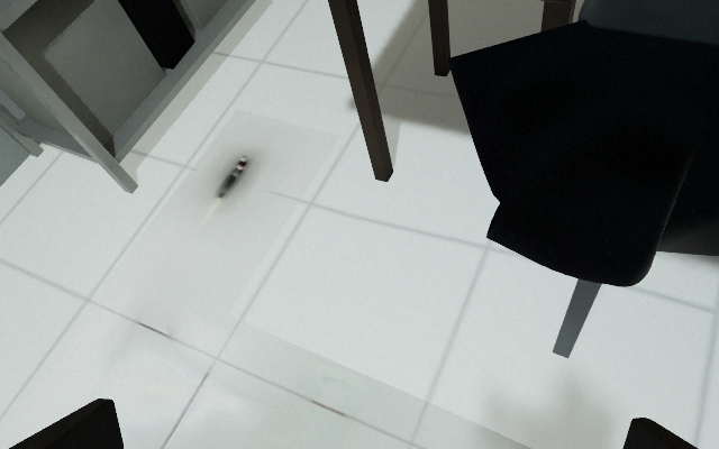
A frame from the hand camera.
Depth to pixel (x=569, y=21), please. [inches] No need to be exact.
29 inches.
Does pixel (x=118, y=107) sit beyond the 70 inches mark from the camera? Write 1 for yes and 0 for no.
0
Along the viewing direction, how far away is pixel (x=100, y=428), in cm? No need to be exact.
10 centimeters.
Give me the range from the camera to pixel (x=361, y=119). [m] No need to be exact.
1.15 meters.
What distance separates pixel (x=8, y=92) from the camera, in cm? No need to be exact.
141 centimeters.
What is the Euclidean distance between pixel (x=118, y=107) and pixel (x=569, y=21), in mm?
1156 millimeters.
